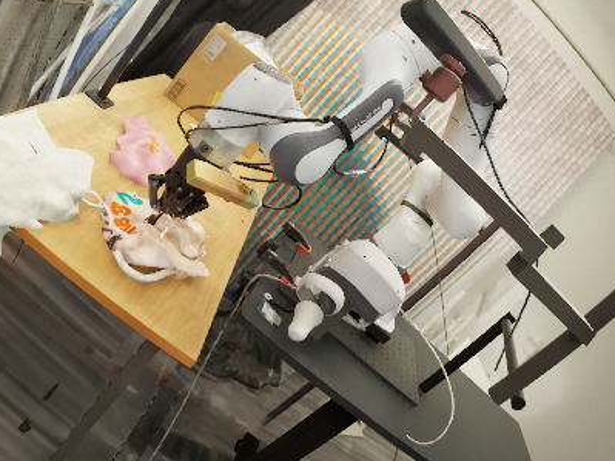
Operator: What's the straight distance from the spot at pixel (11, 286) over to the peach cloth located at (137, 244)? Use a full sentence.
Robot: Measured in 3D, the distance from the spot at pixel (11, 286) to the peach cloth located at (137, 244) is 13.6 inches.
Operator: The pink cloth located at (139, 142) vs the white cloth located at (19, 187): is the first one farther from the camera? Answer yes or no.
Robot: Yes.
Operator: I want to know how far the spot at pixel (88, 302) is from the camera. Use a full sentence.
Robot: The depth of the spot at pixel (88, 302) is 66.8 inches.
